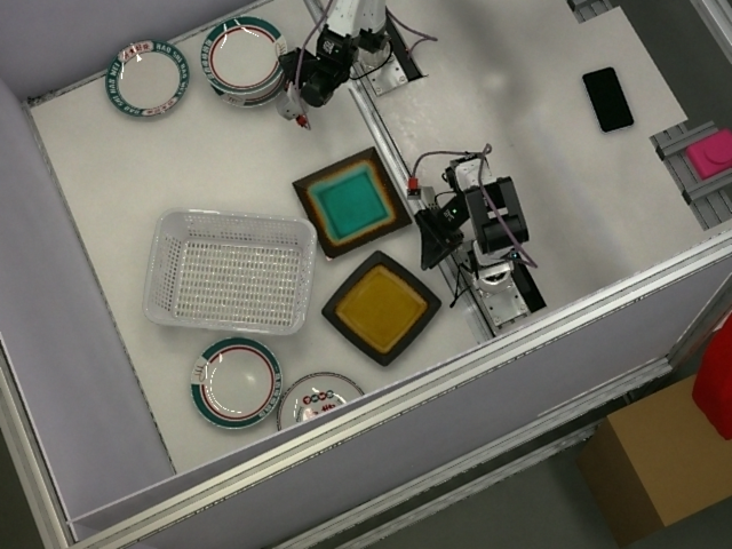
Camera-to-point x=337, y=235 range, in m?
~2.58 m
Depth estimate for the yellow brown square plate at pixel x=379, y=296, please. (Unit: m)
~2.53 m
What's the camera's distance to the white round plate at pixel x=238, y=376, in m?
~2.50 m
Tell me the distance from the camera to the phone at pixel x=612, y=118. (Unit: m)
~2.60 m
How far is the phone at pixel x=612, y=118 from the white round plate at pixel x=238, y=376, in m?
~1.02 m
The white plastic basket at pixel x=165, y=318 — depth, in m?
~2.50 m
